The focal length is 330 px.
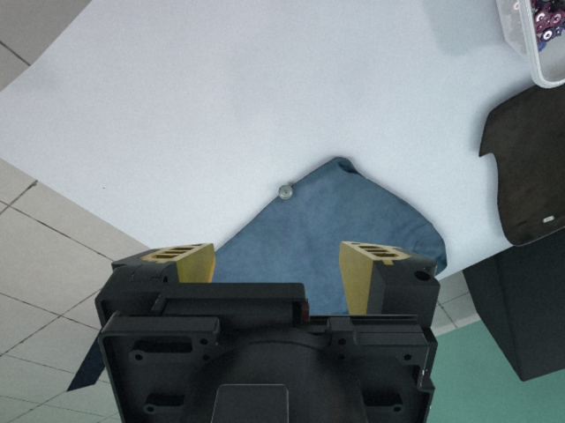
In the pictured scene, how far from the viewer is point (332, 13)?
12.25 inches

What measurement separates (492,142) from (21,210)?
0.956 metres

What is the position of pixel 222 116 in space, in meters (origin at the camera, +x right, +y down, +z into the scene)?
(-0.065, -0.104, 0.363)

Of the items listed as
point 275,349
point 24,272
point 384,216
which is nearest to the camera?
point 275,349

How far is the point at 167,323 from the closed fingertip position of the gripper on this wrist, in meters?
0.106

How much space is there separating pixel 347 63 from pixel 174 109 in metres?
0.187

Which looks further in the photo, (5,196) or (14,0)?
(5,196)

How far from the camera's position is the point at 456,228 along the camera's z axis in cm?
55.0

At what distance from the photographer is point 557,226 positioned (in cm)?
53.9

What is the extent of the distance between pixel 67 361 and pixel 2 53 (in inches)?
45.05

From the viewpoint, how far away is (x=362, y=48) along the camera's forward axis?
1.101ft

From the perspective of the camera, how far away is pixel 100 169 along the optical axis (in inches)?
15.16

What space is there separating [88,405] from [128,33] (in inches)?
71.43

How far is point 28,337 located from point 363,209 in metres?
1.248

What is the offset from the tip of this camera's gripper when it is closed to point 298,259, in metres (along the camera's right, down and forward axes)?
(0.028, 0.050, 0.317)

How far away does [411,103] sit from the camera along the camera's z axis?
1.263ft

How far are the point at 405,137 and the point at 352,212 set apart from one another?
122 mm

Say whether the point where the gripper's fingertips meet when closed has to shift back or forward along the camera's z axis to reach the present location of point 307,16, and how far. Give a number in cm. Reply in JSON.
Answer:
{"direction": "forward", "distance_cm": 11.1}

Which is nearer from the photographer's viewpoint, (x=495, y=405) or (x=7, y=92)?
(x=7, y=92)

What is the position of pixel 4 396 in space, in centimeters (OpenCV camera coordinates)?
(-114.8, 76.5, 137.4)

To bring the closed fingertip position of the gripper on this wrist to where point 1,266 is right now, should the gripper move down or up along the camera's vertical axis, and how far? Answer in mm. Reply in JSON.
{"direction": "down", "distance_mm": 123}

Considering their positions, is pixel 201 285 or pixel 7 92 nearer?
pixel 201 285

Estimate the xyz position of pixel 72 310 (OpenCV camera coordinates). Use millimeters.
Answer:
(-670, 317, 1062)

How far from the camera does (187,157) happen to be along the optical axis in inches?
15.37

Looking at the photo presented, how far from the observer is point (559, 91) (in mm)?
379

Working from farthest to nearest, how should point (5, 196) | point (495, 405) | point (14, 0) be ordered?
point (495, 405) → point (5, 196) → point (14, 0)

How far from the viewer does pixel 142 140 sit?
0.369 meters
